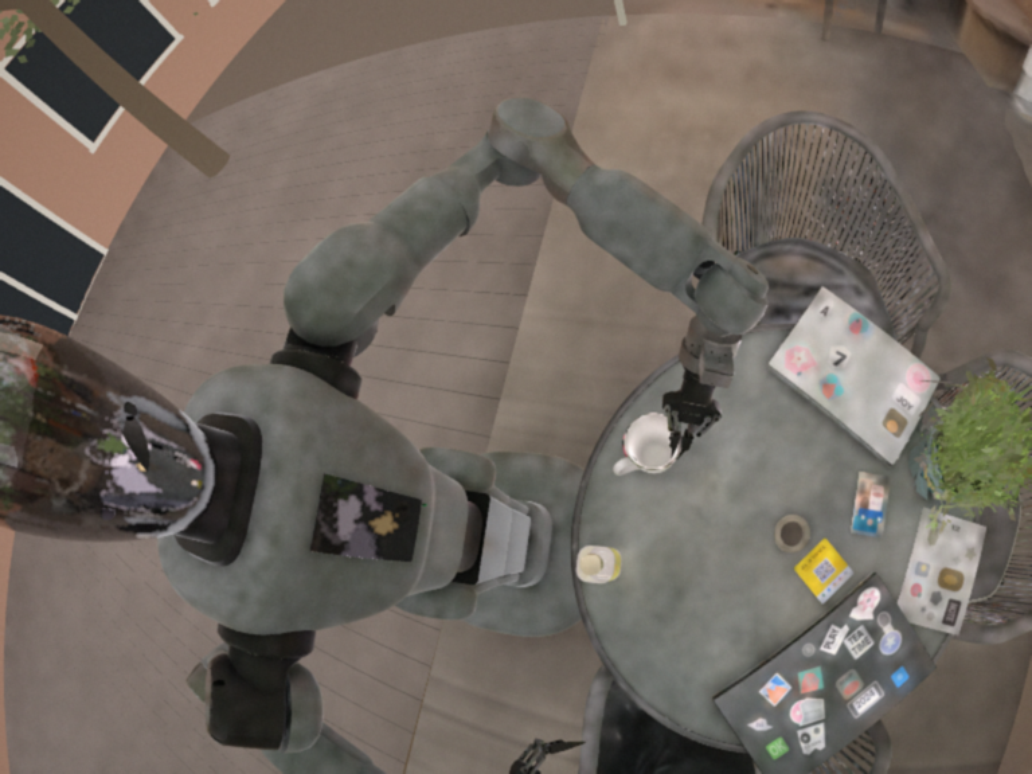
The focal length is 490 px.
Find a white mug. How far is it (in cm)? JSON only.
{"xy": [651, 440], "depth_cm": 86.2}
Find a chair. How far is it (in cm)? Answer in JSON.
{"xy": [788, 300], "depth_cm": 120.6}
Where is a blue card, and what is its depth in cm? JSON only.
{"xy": [867, 522], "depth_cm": 71.0}
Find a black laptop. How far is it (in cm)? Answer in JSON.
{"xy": [847, 648], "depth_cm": 62.9}
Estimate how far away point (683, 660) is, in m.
0.74
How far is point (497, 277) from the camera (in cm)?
205.2
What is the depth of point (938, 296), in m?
0.83
